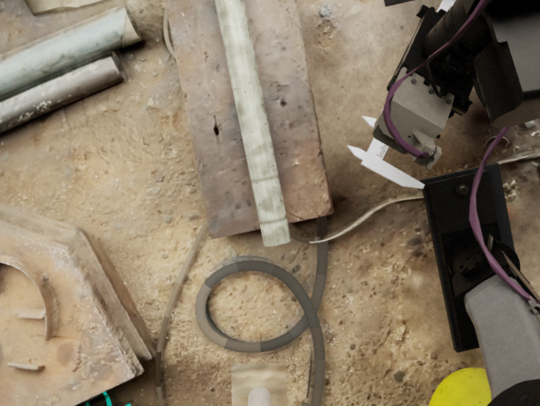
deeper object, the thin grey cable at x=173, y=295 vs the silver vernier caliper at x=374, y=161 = the thin grey cable
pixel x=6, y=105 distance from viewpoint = 71 cm
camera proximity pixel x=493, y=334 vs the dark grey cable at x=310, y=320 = pixel x=493, y=334
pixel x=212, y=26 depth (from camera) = 67 cm
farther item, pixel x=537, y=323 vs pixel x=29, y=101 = pixel x=29, y=101
